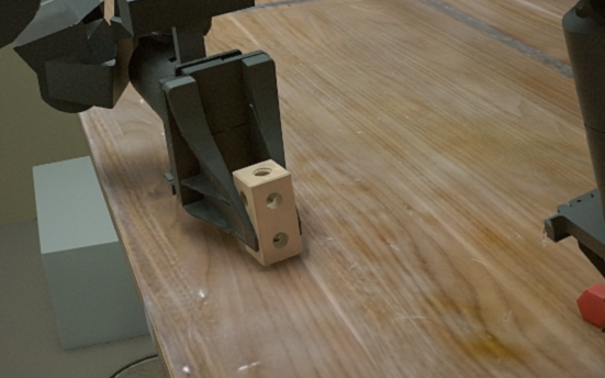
Query: Which one is more in the foreground, the red screw at (603,304) or the spot at (86,221)?
Result: red screw at (603,304)
Query: The spot at (510,235) — depth (inches)? No need to be exact. Number only.
Result: 25
Query: what depth is the wooden block at (259,184) at
Answer in inches. No need to be exact. Number only.
Result: 23
